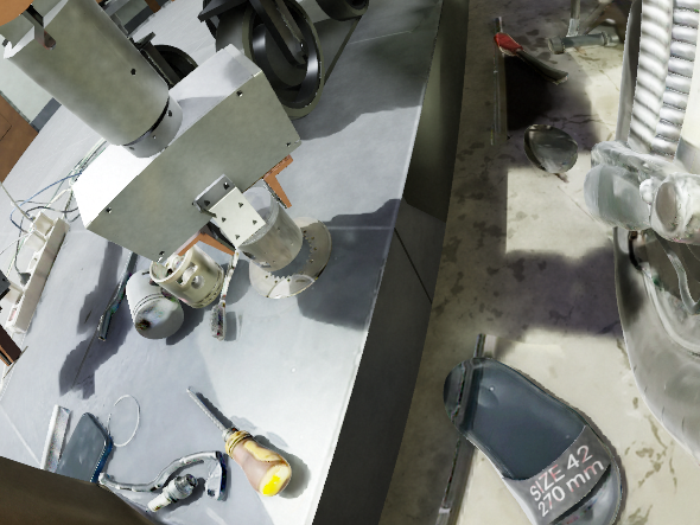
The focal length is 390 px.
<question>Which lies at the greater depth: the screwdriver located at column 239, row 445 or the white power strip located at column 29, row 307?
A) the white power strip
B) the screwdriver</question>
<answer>A</answer>
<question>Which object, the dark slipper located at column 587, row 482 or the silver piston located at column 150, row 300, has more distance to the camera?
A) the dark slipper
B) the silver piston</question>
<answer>B</answer>
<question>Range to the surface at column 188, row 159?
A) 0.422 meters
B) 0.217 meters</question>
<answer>B</answer>
